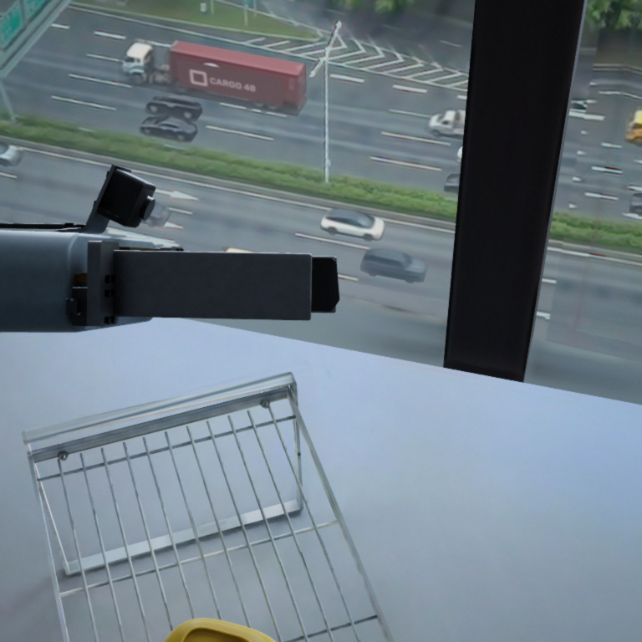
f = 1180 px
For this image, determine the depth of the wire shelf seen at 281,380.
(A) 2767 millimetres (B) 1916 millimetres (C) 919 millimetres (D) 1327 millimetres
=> C
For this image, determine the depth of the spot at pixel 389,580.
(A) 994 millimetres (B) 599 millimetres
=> A
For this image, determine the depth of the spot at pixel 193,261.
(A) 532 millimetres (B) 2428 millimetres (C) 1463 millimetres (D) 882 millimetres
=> A
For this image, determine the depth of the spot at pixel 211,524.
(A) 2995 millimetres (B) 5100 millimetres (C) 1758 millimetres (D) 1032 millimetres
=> D
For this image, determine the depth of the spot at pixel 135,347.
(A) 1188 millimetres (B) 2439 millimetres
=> A
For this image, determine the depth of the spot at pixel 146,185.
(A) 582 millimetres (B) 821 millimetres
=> A
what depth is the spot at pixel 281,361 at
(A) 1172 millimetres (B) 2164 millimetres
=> A
